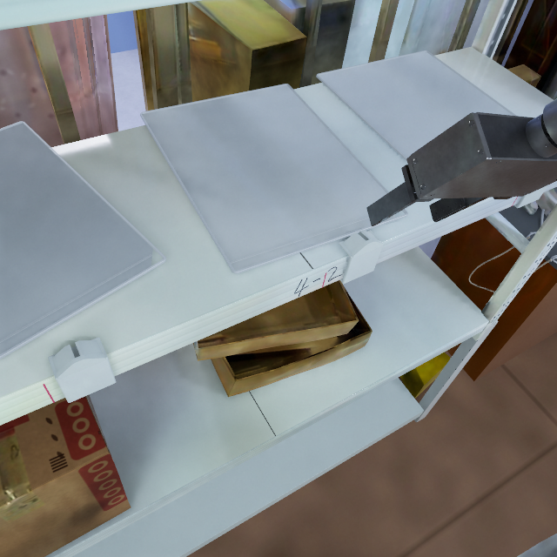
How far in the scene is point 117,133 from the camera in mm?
845

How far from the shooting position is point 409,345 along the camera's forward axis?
4.430 ft

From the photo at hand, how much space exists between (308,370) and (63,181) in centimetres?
73.2

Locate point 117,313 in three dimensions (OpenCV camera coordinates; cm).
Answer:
(-19.9, 4.3, 62.0)

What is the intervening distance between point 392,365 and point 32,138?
3.164 feet

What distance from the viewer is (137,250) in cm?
68.3

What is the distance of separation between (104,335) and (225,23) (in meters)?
0.875

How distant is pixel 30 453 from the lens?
0.787m

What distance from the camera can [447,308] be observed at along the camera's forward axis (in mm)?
1441

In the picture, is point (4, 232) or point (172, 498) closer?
point (4, 232)

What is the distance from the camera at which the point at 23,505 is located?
77.4 centimetres

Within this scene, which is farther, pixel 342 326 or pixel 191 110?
pixel 342 326

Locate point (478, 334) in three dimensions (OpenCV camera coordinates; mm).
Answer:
(590, 166, 1484)

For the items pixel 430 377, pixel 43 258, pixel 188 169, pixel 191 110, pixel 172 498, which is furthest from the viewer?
pixel 430 377

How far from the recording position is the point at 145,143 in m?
0.835

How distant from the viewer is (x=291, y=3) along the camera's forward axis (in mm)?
1261

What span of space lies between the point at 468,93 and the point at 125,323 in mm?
830
